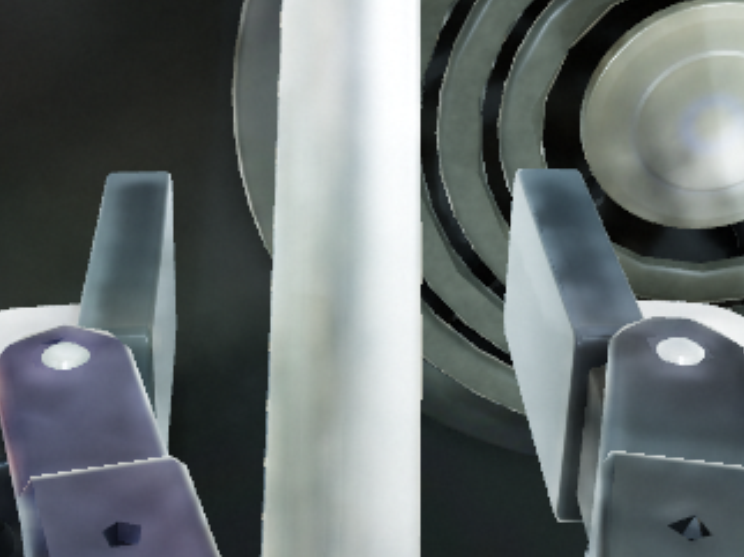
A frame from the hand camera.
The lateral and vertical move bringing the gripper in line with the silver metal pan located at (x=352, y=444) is 0 centimeters to the right and 6 centimeters down.
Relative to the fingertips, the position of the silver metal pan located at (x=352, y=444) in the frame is lower.
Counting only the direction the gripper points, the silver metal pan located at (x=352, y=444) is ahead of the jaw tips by 4 centimeters.
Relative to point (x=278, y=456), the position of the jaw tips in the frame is higher.
